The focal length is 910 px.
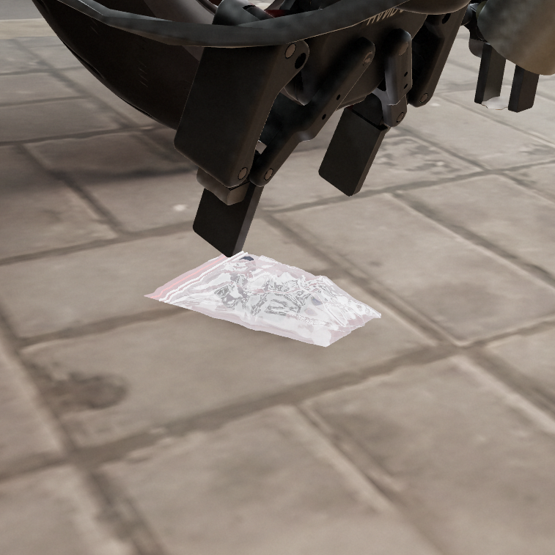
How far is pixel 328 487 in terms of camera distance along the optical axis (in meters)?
0.362

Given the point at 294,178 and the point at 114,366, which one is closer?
the point at 114,366

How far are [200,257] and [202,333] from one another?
0.091m

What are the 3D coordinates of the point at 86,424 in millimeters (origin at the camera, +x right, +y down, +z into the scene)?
(-83, 64, 395)

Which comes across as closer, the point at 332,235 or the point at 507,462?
the point at 507,462

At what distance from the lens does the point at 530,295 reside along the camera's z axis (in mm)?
521

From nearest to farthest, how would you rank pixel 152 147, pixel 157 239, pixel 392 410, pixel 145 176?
pixel 392 410, pixel 157 239, pixel 145 176, pixel 152 147

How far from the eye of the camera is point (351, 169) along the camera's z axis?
43.4 centimetres

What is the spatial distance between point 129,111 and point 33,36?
302mm

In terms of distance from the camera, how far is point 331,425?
40.0 cm

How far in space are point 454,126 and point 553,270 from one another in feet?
0.936

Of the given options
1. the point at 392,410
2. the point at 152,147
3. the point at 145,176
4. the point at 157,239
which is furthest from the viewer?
the point at 152,147

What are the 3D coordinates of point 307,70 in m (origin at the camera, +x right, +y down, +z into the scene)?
(0.011, -0.074, 0.334)

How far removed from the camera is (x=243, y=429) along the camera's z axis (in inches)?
15.58

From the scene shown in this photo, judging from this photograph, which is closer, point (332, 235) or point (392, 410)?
point (392, 410)

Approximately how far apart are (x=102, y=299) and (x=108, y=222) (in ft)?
0.346

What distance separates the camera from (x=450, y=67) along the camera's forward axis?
1.000 metres

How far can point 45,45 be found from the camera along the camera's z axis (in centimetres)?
101.0

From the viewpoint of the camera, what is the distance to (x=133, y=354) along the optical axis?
1.471ft

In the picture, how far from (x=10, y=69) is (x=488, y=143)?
47.1 cm

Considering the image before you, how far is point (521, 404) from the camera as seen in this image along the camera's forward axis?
42.1 centimetres

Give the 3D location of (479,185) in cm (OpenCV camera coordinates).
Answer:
(15.0, -6.8, 67.8)

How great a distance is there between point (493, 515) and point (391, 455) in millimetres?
52
